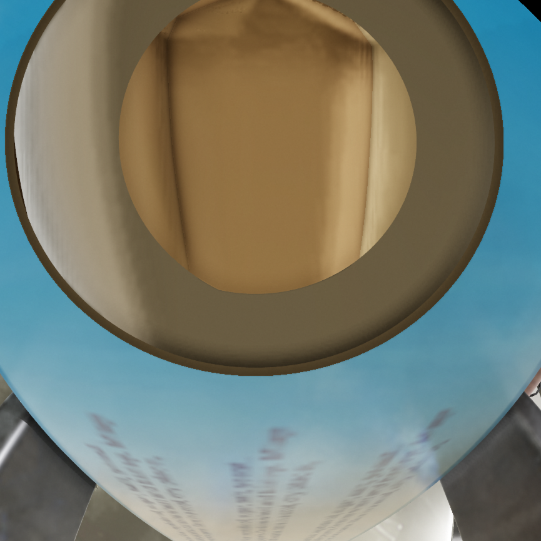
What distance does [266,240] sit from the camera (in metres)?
0.068

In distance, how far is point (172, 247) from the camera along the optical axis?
0.188 feet

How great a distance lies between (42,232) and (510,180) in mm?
32

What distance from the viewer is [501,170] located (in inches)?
0.46

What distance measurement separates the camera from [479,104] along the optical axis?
0.042 ft

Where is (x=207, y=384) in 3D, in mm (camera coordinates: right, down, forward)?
(-4, 7, 17)

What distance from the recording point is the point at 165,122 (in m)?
0.050

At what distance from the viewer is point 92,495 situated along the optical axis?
0.440 feet

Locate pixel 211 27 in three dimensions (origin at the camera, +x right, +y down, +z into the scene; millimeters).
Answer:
(-11, -53, 44)

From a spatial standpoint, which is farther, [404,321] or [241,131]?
[241,131]

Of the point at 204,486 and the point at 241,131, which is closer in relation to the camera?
the point at 204,486

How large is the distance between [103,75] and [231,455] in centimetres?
3.1

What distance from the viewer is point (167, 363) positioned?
0.016m

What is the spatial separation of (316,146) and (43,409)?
6.6 cm

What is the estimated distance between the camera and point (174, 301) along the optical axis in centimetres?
1.8

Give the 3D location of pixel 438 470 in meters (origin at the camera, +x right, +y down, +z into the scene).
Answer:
(0.026, 0.028, 0.029)

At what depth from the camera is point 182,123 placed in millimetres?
53

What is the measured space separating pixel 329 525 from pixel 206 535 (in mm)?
30

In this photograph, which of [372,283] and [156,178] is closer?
[372,283]

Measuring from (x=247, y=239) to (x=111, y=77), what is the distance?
2.22 inches

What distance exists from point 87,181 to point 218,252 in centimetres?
5.3
